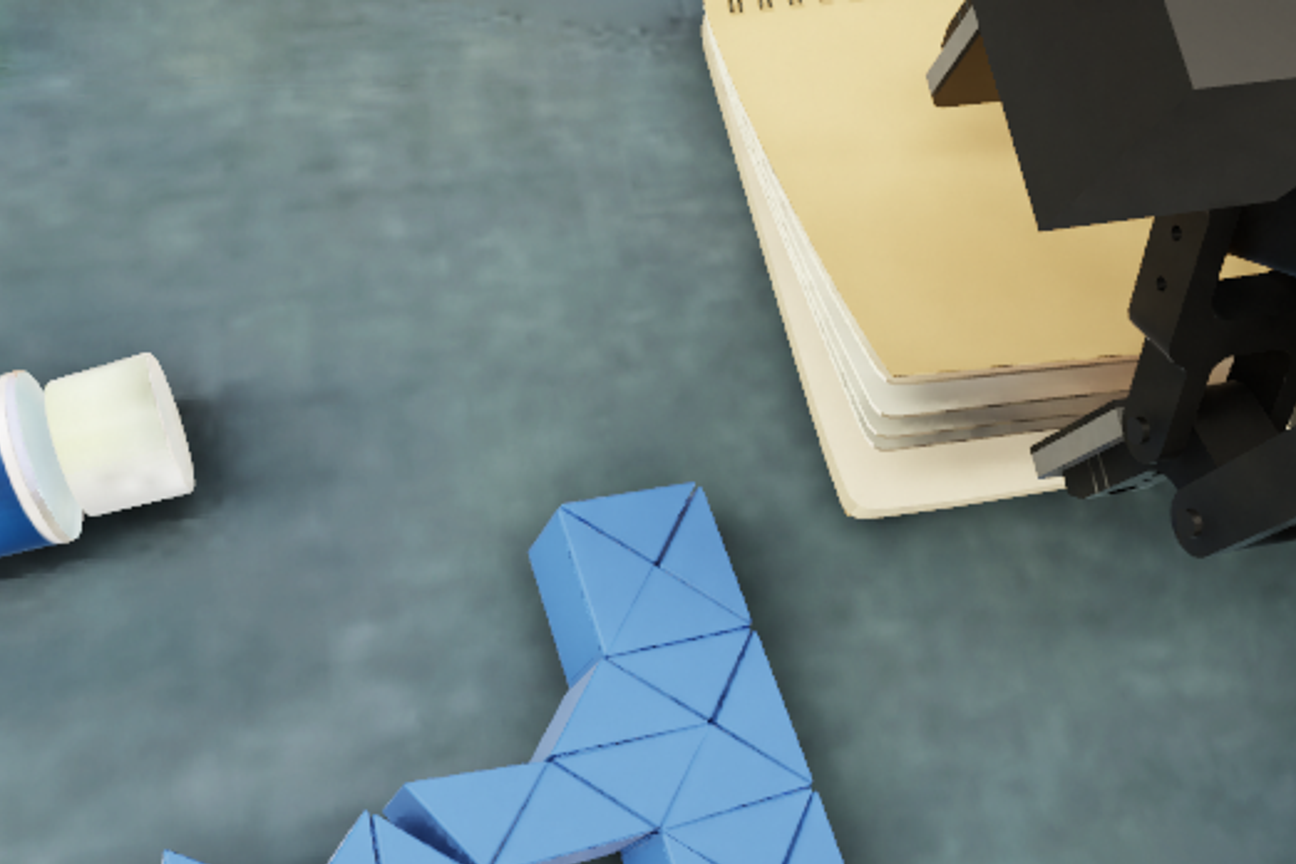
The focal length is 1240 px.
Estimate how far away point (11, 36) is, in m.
0.314
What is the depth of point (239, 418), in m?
0.280
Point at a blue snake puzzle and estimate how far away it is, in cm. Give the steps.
Pixel: (681, 696)
Endpoints: (580, 502), (580, 861)
Size in the image = 861 - 502 = 359 px
Real size ≈ 6.9 cm
Depth = focal length × real size / size in the image = 1240 × 6.9 / 359 = 23.8 cm
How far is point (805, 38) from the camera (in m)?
0.321
